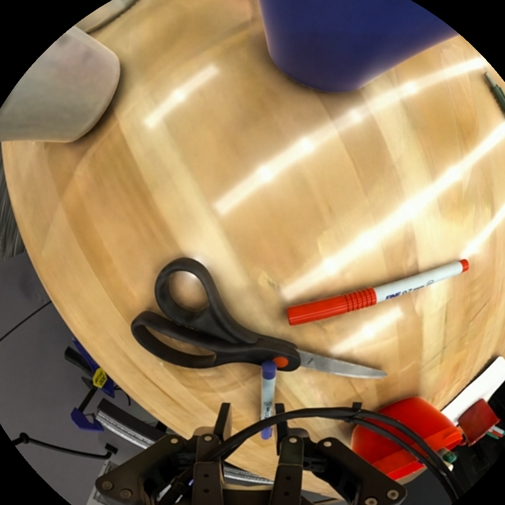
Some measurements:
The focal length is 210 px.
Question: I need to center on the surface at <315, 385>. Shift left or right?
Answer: right

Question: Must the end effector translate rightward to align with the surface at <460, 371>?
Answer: yes

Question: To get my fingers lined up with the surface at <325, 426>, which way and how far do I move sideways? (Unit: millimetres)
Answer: right by 78 mm

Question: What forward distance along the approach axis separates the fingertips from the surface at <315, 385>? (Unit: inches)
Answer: 0.9 in

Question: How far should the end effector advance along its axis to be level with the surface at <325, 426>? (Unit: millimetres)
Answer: 55 mm

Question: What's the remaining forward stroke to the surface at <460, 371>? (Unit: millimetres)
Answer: 31 mm

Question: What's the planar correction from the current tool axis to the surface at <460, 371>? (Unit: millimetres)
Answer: right by 265 mm, down by 27 mm

